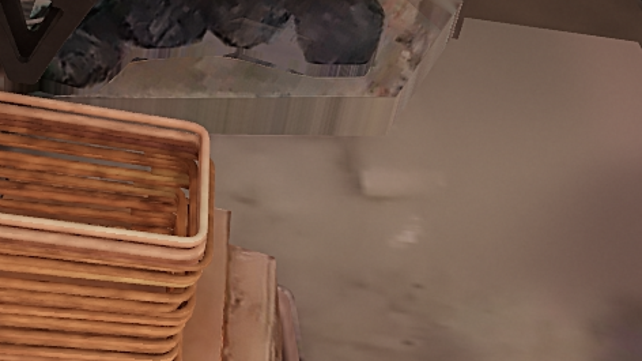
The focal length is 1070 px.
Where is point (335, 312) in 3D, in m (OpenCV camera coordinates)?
(0.028, 0.263, 2.150)

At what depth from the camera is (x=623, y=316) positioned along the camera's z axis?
2.308m

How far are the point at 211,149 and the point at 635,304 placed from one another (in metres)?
1.008

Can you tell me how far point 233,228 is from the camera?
2.291 m

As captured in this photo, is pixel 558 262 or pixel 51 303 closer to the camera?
pixel 51 303

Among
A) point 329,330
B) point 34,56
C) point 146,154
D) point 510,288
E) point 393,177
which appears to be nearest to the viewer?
point 34,56

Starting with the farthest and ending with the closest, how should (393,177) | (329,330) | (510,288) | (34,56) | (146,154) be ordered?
(393,177)
(510,288)
(329,330)
(146,154)
(34,56)

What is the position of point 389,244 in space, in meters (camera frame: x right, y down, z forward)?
(0.150, 0.139, 2.348)

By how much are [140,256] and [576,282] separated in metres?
1.955

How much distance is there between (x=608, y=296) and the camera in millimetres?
2351

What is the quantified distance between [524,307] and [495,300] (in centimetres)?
6.1

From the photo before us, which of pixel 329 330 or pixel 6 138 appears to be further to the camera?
pixel 329 330

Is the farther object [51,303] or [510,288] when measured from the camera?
[510,288]

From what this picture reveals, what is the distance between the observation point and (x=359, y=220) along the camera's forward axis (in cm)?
239.4

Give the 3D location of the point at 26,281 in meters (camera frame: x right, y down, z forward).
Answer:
(-0.155, 0.053, 0.562)

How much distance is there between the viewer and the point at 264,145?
254.7 centimetres

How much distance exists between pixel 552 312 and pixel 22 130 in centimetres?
181.2

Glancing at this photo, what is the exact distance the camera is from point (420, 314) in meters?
2.195

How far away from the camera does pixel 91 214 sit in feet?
2.174

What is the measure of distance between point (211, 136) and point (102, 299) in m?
1.966

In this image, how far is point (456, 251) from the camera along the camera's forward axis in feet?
7.784

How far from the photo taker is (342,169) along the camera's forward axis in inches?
99.57

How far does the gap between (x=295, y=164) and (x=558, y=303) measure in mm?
671
